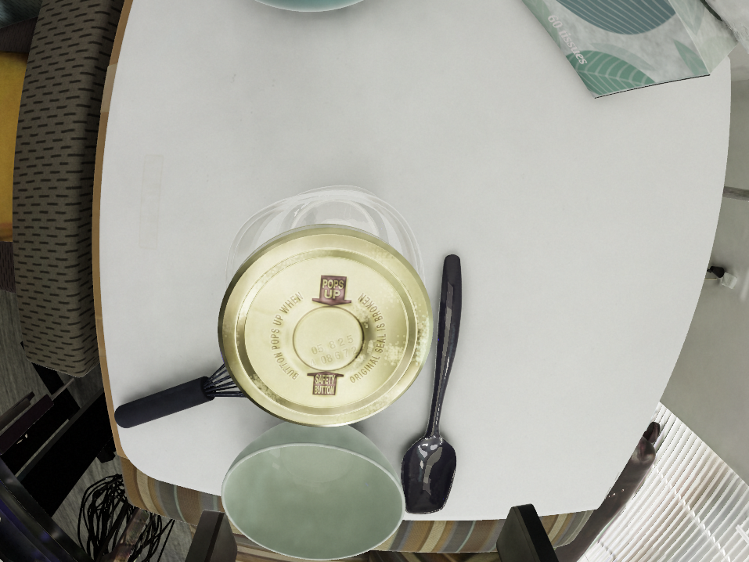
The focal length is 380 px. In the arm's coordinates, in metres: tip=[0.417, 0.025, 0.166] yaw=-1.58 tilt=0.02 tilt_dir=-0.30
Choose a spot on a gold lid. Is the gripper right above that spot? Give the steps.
Gold lid: at (334, 351)
Spot straight below the gripper: (356, 324)
Offset right in the image: about -0.010 m
Offset up in the image: about 0.047 m, after correcting for the viewing angle (in raw pixels, the point is below the landing spot)
Image right, in the arm's axes = (cos(yaw), sin(yaw)) = (cos(-1.58), sin(-1.58)) = (-0.009, -1.000)
Image up, in the arm's axes = (-sin(yaw), cos(yaw)) = (1.000, -0.009)
Move = offset right * image right + offset up * image up = -0.010 * (-0.009, -1.000) + 0.047 * (1.000, -0.009) = (0.047, 0.010) m
Goal = tip + move = (0.417, 0.025) + (0.047, 0.010) = (0.464, 0.035) m
Distance to move = sqrt(0.047^2 + 0.010^2) = 0.048 m
Lined up (within 0.02 m)? 0.048 >= 0.02, so no
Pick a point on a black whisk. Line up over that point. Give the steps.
Black whisk: at (168, 406)
Spot straight below the gripper: (356, 324)
Offset right in the image: about -0.160 m
Offset up in the image: about -0.079 m
Image right, in the arm's axes = (cos(yaw), sin(yaw)) = (cos(-1.58), sin(-1.58)) = (-0.009, -1.000)
Image up, in the arm's axes = (-sin(yaw), cos(yaw)) = (1.000, -0.009)
Move = offset right * image right + offset up * image up = -0.160 * (-0.009, -1.000) + (-0.079) * (1.000, -0.009) = (-0.078, 0.161) m
Goal = tip + move = (0.417, 0.025) + (-0.078, 0.161) = (0.339, 0.186) m
Distance to move = sqrt((-0.078)^2 + 0.161^2) = 0.179 m
Already lined up (within 0.02 m)? 0.179 >= 0.02, so no
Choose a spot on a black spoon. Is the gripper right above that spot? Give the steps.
Black spoon: at (421, 464)
Spot straight below the gripper: (356, 324)
Offset right in the image: about 0.064 m
Offset up in the image: about -0.159 m
Image right, in the arm's axes = (cos(yaw), sin(yaw)) = (cos(-1.58), sin(-1.58)) = (-0.009, -1.000)
Image up, in the arm's axes = (-sin(yaw), cos(yaw)) = (1.000, -0.009)
Move = offset right * image right + offset up * image up = 0.064 * (-0.009, -1.000) + (-0.159) * (1.000, -0.009) = (-0.160, -0.063) m
Goal = tip + move = (0.417, 0.025) + (-0.160, -0.063) = (0.257, -0.038) m
Distance to move = sqrt((-0.160)^2 + (-0.063)^2) = 0.172 m
Lined up (within 0.02 m)? 0.172 >= 0.02, so no
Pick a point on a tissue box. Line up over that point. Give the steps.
Tissue box: at (621, 41)
Spot straight below the gripper: (356, 324)
Offset right in the image: about 0.176 m
Offset up in the image: about 0.209 m
Image right, in the arm's axes = (cos(yaw), sin(yaw)) = (cos(-1.58), sin(-1.58)) = (-0.009, -1.000)
Image up, in the arm's axes = (-sin(yaw), cos(yaw)) = (1.000, -0.009)
Move = offset right * image right + offset up * image up = 0.176 * (-0.009, -1.000) + 0.209 * (1.000, -0.009) = (0.207, -0.178) m
Goal = tip + move = (0.417, 0.025) + (0.207, -0.178) = (0.624, -0.153) m
Distance to move = sqrt(0.207^2 + (-0.178)^2) = 0.273 m
Already lined up (within 0.02 m)? 0.273 >= 0.02, so no
